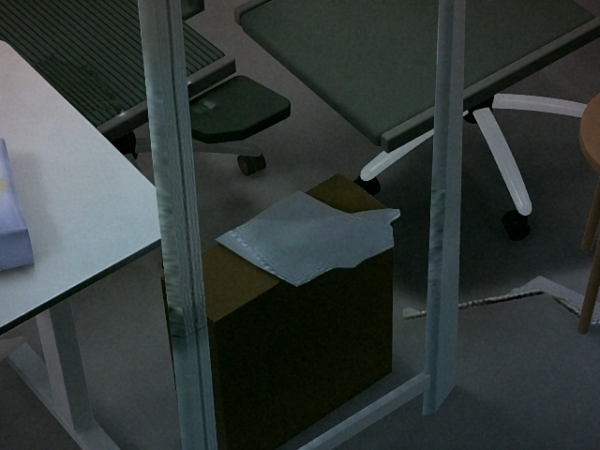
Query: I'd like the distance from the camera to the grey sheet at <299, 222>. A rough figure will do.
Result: 302 centimeters
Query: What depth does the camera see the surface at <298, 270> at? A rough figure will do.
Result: 294 centimeters
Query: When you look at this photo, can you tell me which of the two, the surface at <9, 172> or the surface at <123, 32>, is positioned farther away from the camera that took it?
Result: the surface at <123, 32>
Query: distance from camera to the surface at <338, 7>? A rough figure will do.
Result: 344 centimeters
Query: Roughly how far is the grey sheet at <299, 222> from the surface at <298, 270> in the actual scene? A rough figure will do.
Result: 12 centimeters
